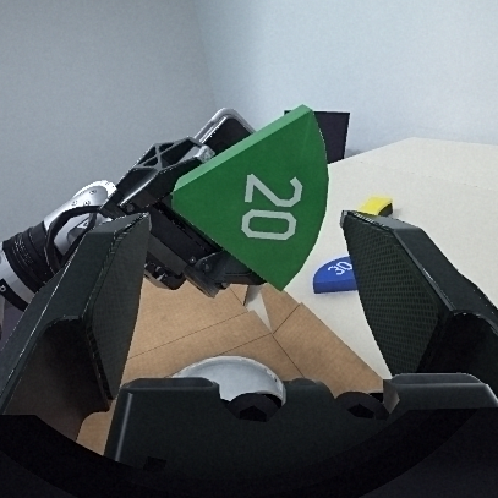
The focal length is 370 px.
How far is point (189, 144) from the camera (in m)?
0.139
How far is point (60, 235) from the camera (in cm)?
28.4
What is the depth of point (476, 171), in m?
0.659
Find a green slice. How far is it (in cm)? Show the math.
Pixel: (247, 211)
Opposite edges: (222, 247), (317, 123)
Size in pixels = √((317 − 222)² + (247 − 123)²) = 156 px
Actual size ≈ 4.8 cm
Distance = focal length × actual size ÷ size in pixels = 370 × 4.8 ÷ 156 = 11.4 cm
